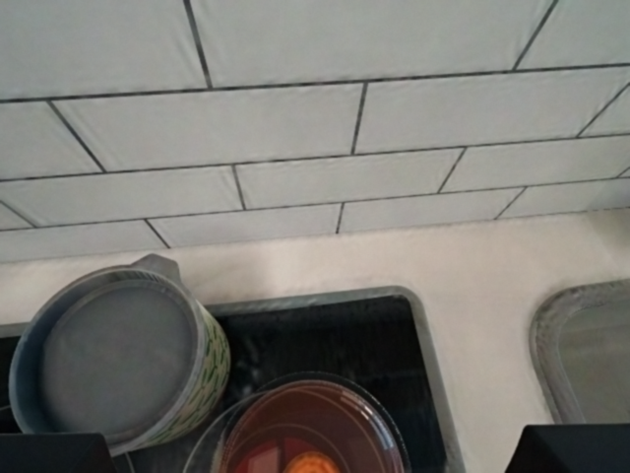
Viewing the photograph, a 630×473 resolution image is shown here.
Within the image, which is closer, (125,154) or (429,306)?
(125,154)

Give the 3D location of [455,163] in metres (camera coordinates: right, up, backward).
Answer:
(0.064, 0.033, -0.162)

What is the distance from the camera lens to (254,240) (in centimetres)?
21.0

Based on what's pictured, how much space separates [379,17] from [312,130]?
45 mm

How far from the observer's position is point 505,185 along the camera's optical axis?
186 mm

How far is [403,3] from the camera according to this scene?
9.4cm

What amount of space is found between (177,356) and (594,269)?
230 mm

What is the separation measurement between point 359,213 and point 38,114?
141 mm

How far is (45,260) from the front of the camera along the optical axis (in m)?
0.201

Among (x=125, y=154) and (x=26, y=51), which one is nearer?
(x=26, y=51)

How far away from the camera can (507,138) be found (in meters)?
0.150

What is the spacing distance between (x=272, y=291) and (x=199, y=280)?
0.041 m

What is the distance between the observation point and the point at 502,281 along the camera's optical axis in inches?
8.00

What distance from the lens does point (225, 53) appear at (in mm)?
101

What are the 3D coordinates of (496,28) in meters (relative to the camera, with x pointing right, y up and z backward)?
(0.053, 0.061, -0.103)

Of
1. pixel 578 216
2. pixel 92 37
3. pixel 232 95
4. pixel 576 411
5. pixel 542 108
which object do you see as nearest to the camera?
pixel 92 37

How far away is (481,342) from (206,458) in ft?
0.480

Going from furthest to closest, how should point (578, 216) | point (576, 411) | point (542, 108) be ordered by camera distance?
point (578, 216) → point (576, 411) → point (542, 108)

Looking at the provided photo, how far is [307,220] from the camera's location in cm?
19.5

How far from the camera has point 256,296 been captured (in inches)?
7.69

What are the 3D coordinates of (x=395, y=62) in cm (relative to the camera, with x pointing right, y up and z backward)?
(2.5, 5.4, -11.0)

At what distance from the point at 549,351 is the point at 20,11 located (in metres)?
0.242
